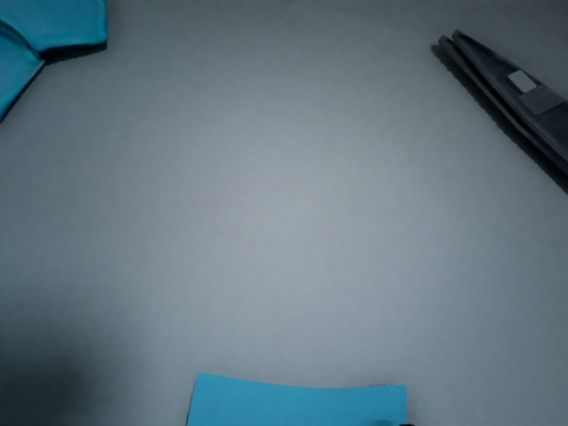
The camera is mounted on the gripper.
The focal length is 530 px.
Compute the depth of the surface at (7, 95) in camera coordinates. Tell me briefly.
I'd say 16.0 cm.
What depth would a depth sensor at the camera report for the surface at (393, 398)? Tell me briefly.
About 11.2 cm from the camera.
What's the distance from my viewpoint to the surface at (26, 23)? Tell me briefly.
Looks like 16.7 cm.
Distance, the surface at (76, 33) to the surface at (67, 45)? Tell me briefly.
roughly 0.5 cm
